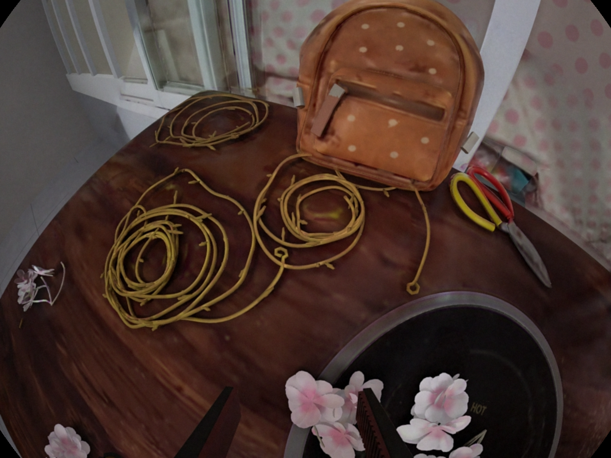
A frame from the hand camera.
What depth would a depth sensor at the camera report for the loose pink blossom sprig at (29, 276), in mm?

184 millimeters.

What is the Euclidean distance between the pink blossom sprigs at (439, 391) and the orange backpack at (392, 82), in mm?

264 millimeters.

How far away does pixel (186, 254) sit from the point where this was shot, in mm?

235 millimeters.

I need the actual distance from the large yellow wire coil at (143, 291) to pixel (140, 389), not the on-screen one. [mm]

93 millimeters.

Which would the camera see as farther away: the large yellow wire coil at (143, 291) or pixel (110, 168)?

Pixel (110, 168).

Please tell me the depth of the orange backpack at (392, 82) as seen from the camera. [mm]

192 millimeters.

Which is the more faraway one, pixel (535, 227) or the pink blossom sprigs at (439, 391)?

Pixel (535, 227).

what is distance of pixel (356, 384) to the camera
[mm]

159 millimeters.

